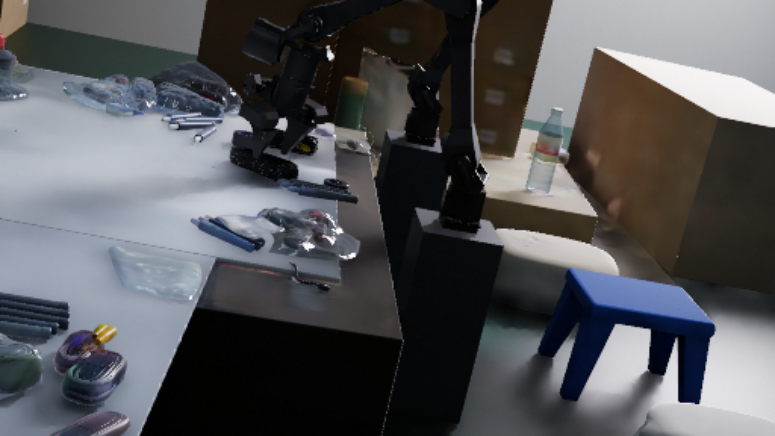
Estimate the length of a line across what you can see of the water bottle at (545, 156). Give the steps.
True size ≈ 22.9 cm
Edge pixels: (536, 193), (558, 107)
Size in the image = √((558 − 536)² + (193 − 107)²) = 89 px
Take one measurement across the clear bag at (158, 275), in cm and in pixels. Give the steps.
True size ≈ 11.1 cm
Edge pixels: (113, 266), (199, 283)
Size in the image = √((199 − 113)² + (283 − 266)²) = 88 px
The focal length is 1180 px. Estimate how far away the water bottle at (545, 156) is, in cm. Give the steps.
Distance from the camera = focal length × true size ÷ size in the image = 1180 × 22.9 ÷ 89 = 303.6 cm
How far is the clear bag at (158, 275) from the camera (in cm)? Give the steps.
Distance from the camera = focal length × true size ÷ size in the image = 1180 × 11.1 ÷ 88 = 148.8 cm
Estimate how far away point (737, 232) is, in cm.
326.6
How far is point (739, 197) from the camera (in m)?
3.235
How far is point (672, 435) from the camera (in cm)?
195.1
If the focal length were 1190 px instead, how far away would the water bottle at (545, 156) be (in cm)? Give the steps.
Distance from the camera = focal length × true size ÷ size in the image = 1190 × 22.9 ÷ 89 = 306.2 cm
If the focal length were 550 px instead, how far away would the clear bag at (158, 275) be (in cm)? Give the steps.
Distance from the camera = focal length × true size ÷ size in the image = 550 × 11.1 ÷ 88 = 69.4 cm
